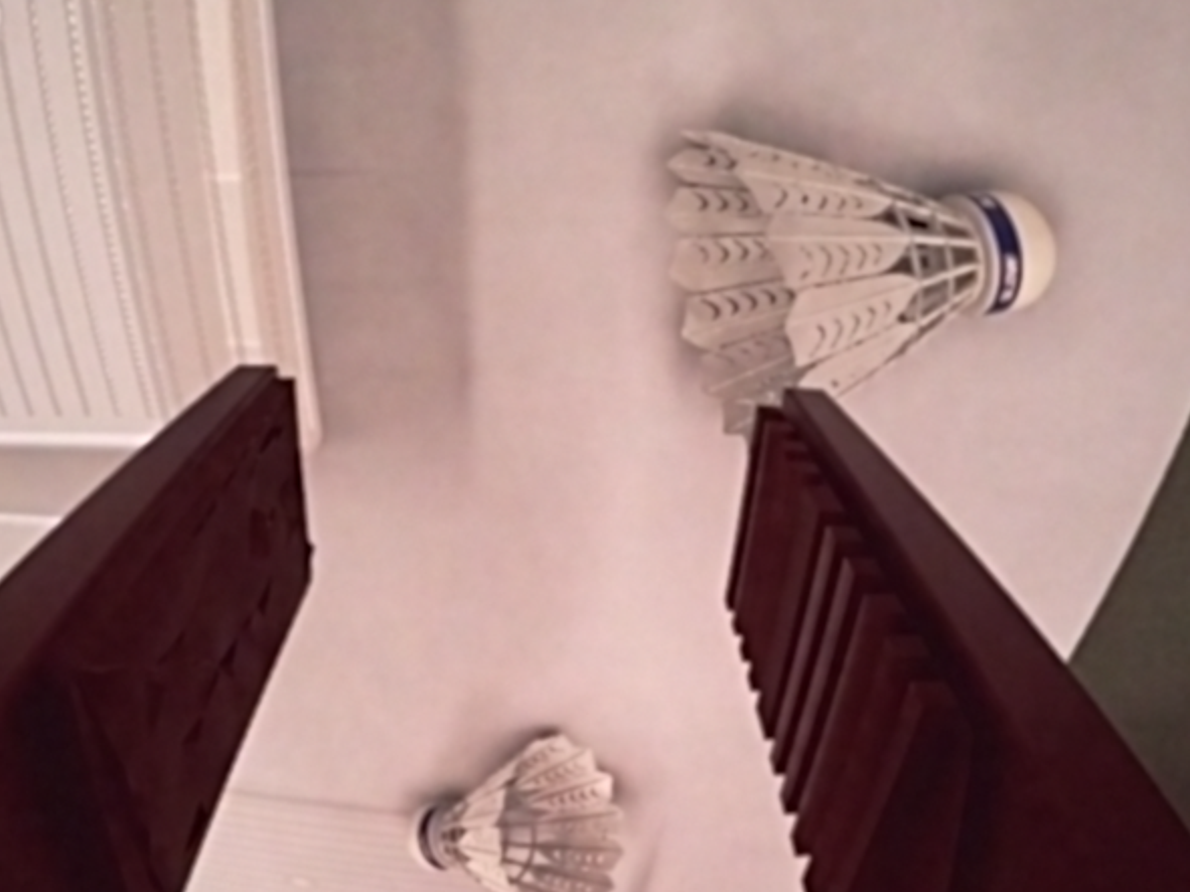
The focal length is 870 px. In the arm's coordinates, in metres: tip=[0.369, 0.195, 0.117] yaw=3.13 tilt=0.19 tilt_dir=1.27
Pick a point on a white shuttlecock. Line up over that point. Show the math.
White shuttlecock: at (1017, 254)
Going straight down, the gripper lands at: (574, 156)
Gap right in the image ≈ 0.089 m
Gap up in the image ≈ -0.001 m
Image right, in the arm's axes = (cos(yaw), sin(yaw)) = (cos(3.13), sin(3.13)) = (-1.000, 0.012)
Image up, in the arm's axes = (-sin(yaw), cos(yaw)) = (-0.012, -1.000)
Move = gap right * image right + gap up * image up = 0.089 * (-1.000, 0.012) + (-0.001) * (-0.012, -1.000) = (-0.089, 0.002) m
New position = tip + move = (0.369, 0.195) + (-0.089, 0.002) = (0.280, 0.197) m
Distance to move = sqrt((-0.089)^2 + 0.002^2) = 0.089 m
Lined up already (within 0.02 m)? 0.089 >= 0.02, so no
